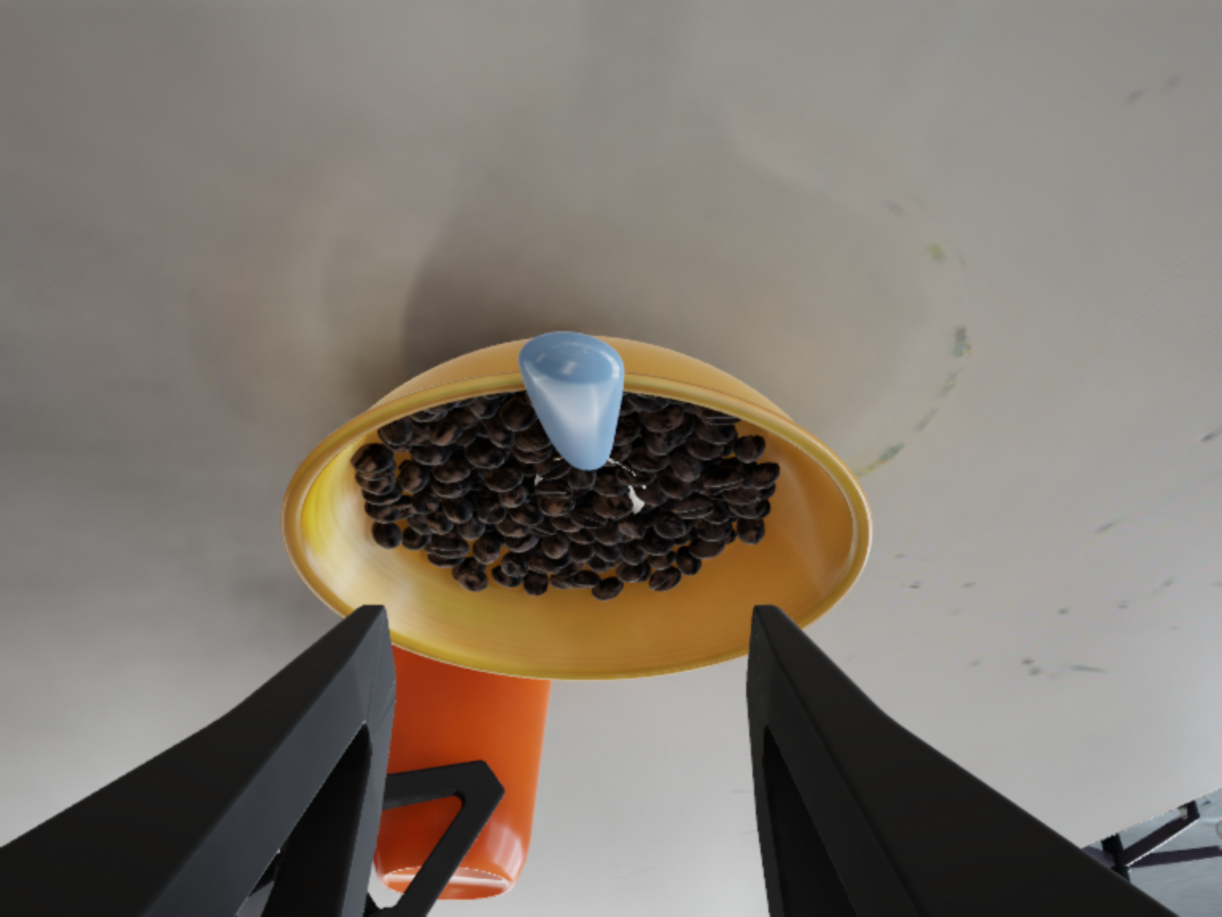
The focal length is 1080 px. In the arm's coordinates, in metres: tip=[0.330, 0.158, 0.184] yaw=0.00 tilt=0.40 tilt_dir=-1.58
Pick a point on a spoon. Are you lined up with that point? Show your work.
Spoon: at (564, 405)
Going straight down, the gripper lands at: (588, 19)
Error right in the picture ≈ -0.005 m
Error up in the picture ≈ -0.040 m
Picture right, in the arm's axes = (cos(yaw), sin(yaw)) = (cos(0.00), sin(0.00)) = (1.000, 0.000)
Picture up, in the arm's axes = (-sin(yaw), cos(yaw)) = (0.000, 1.000)
Move = error right × picture right + error up × picture up = -0.005 × (1.000, 0.000) + (-0.040) × (0.000, 1.000) = (-0.005, -0.040) m
Goal = tip + move = (0.330, 0.158) + (-0.005, -0.040) = (0.325, 0.118) m
Length of the move = √((-0.005)² + (-0.040)²) = 0.040 m
Lined up (within 0.02 m)? 0.040 ≥ 0.02, so no
